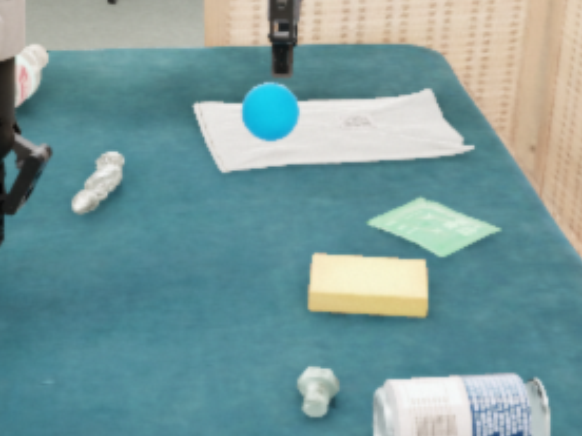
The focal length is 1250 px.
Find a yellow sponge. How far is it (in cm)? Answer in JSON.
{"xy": [346, 279], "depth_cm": 106.8}
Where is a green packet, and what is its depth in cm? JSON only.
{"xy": [448, 232], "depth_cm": 118.7}
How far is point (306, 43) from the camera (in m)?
1.701
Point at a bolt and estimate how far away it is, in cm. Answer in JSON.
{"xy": [315, 384], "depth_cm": 92.4}
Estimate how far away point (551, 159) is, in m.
1.749
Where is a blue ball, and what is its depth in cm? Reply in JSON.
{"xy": [266, 114], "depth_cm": 133.3}
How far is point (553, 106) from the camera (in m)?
1.727
